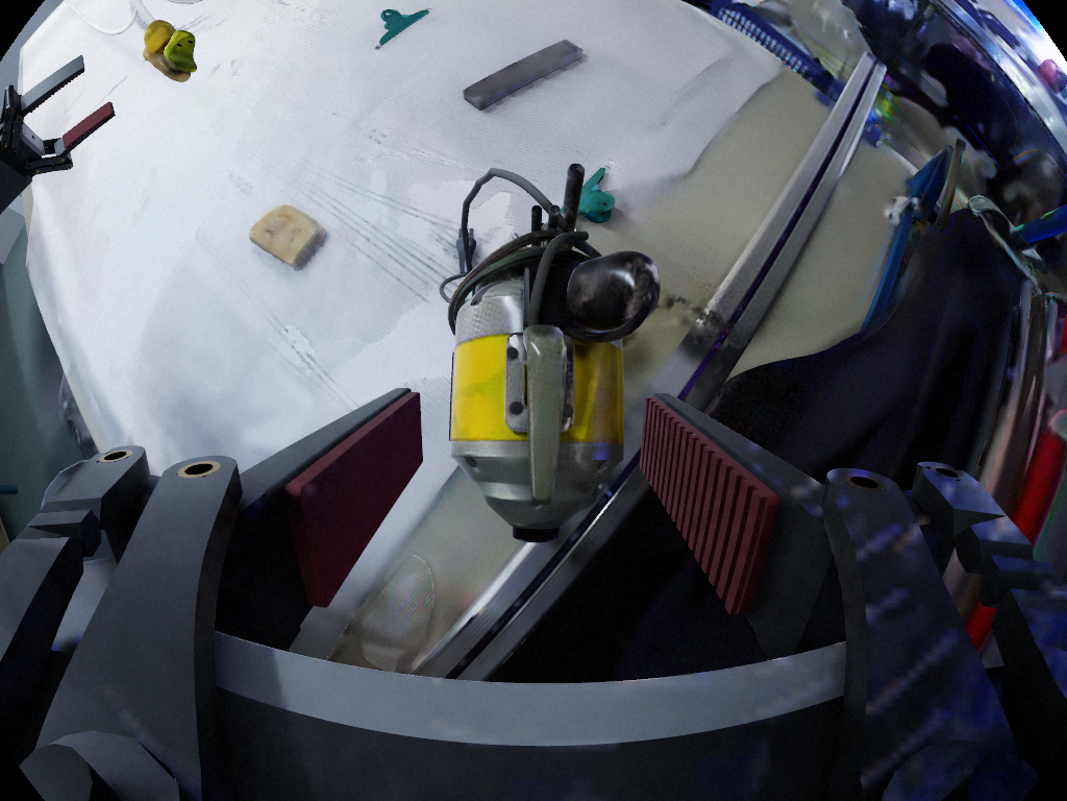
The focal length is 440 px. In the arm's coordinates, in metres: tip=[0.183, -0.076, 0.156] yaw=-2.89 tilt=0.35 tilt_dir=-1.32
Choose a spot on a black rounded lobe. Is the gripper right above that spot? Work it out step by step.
Black rounded lobe: at (614, 276)
Going straight down, the gripper lands at: (531, 437)
Error right in the image ≈ 0.037 m
Error up in the image ≈ 0.074 m
Image right, in the arm's axes = (cos(yaw), sin(yaw)) = (cos(-2.89), sin(-2.89)) = (-0.969, -0.249)
Image up, in the arm's axes = (-sin(yaw), cos(yaw)) = (0.249, -0.969)
Move = error right * image right + error up * image up = 0.037 * (-0.969, -0.249) + 0.074 * (0.249, -0.969) = (-0.017, -0.081) m
New position = tip + move = (0.183, -0.076) + (-0.017, -0.081) = (0.166, -0.157) m
Distance to move = sqrt((-0.017)^2 + (-0.081)^2) = 0.083 m
Lined up (within 0.02 m)? 0.083 >= 0.02, so no
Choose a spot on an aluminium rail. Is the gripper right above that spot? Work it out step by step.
Aluminium rail: at (526, 586)
Going straight down, the gripper lands at: (531, 437)
Error right in the image ≈ -0.002 m
Error up in the image ≈ -0.169 m
Image right, in the arm's axes = (cos(yaw), sin(yaw)) = (cos(-2.89), sin(-2.89)) = (-0.969, -0.249)
Image up, in the arm's axes = (-sin(yaw), cos(yaw)) = (0.249, -0.969)
Move = error right * image right + error up * image up = -0.002 * (-0.969, -0.249) + (-0.169) * (0.249, -0.969) = (-0.040, 0.164) m
New position = tip + move = (0.183, -0.076) + (-0.040, 0.164) = (0.143, 0.088) m
Distance to move = sqrt((-0.040)^2 + 0.164^2) = 0.169 m
Lined up (within 0.02 m)? 0.169 >= 0.02, so no
